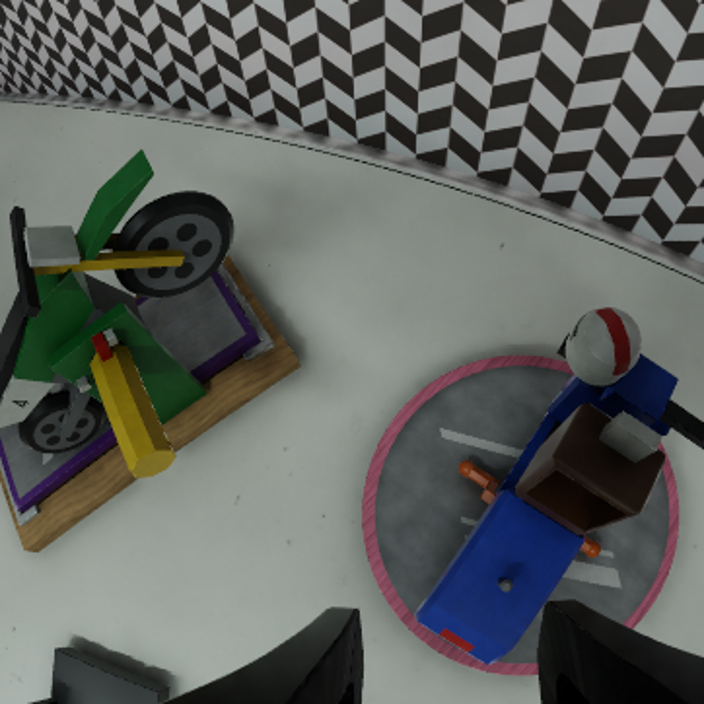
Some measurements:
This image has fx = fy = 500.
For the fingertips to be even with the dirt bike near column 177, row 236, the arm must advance 10.8 centimetres.
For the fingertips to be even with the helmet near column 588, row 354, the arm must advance 5.9 centimetres.
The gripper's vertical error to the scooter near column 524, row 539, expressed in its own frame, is 3.0 centimetres down.
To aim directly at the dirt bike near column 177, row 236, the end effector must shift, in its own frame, up.
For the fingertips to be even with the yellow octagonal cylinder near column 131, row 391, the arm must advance 9.0 centimetres.
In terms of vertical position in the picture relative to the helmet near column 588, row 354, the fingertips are further down.
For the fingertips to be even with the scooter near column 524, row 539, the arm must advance 9.2 centimetres.
